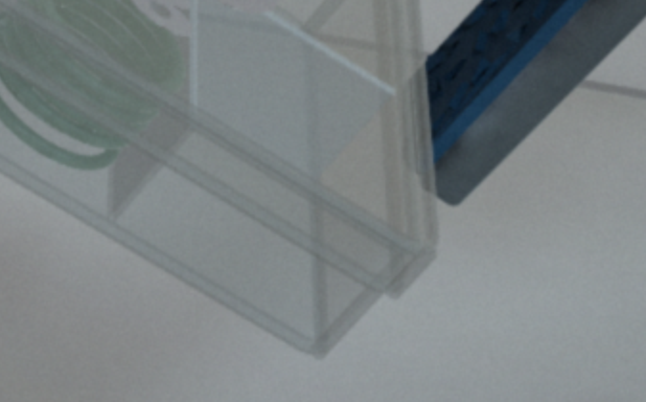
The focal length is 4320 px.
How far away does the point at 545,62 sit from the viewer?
1.661ft

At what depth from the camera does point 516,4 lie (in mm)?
512

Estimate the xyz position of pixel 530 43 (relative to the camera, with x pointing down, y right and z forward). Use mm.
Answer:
(-18, 24, 505)

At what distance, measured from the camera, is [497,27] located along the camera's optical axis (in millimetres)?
513

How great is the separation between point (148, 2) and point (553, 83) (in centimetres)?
5.1

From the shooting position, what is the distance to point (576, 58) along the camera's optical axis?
0.506 metres

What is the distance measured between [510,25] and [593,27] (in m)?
0.012

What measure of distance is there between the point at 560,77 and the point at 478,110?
0.011m

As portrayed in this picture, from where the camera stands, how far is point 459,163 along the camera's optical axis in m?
0.514

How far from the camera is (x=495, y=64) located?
0.509 m

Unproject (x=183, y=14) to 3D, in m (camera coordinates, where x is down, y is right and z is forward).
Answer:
(-0.021, -0.016, 0.492)

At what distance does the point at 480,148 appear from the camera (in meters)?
0.513

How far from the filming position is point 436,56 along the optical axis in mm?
525

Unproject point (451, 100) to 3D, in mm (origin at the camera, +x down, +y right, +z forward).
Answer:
(-12, 15, 513)

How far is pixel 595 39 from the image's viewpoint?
50.4 cm
